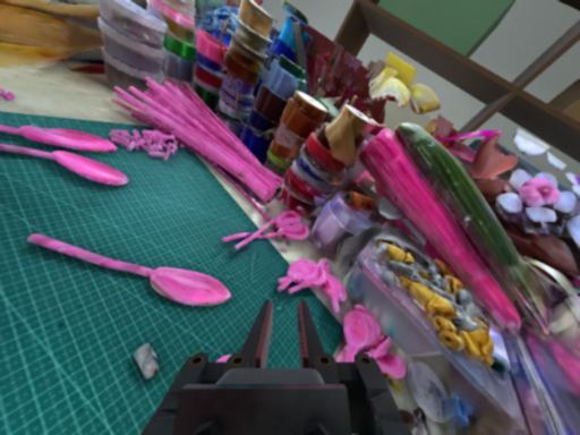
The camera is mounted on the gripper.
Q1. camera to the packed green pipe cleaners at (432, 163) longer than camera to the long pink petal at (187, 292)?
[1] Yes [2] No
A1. 1

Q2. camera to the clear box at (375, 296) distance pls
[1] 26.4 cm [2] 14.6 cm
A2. 1

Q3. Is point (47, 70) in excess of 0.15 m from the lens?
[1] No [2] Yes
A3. 2

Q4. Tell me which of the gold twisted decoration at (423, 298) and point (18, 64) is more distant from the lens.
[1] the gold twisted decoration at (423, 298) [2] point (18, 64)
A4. 2

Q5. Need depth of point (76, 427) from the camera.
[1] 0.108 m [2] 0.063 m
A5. 1

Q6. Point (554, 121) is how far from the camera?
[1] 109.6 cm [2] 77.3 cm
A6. 2

